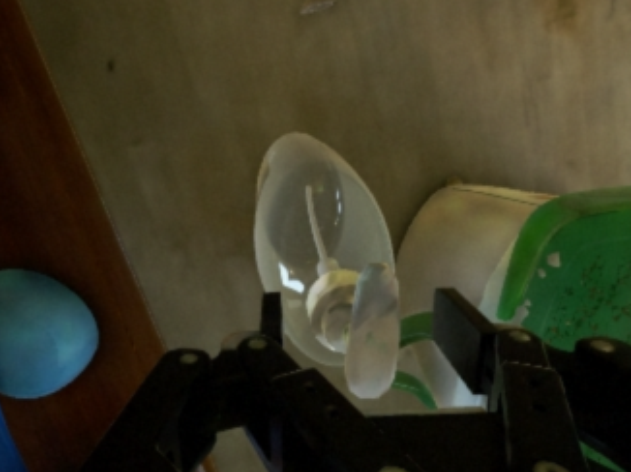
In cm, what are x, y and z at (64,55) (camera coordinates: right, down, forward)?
(-19.8, -14.2, 33.1)

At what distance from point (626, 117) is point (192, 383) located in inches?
16.90

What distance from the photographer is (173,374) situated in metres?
0.11

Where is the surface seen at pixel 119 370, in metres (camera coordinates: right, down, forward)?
(-0.110, 0.075, 0.234)

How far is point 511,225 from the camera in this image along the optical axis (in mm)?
236

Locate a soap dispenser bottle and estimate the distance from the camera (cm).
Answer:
(318, 285), 17.6 cm

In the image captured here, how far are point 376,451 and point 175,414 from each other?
1.78 inches

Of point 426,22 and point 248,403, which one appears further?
point 426,22

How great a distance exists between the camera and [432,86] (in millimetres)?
373

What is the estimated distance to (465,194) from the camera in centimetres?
33.2

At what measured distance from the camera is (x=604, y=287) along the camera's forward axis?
0.19 meters

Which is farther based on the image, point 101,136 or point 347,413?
point 101,136

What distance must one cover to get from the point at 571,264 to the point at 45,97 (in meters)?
0.24

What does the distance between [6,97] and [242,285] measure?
245 millimetres

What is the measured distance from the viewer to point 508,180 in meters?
0.40

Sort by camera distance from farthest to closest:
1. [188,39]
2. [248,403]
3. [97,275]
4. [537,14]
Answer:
1. [537,14]
2. [188,39]
3. [97,275]
4. [248,403]

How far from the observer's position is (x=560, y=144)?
15.69 inches

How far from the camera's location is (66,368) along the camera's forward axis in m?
0.21
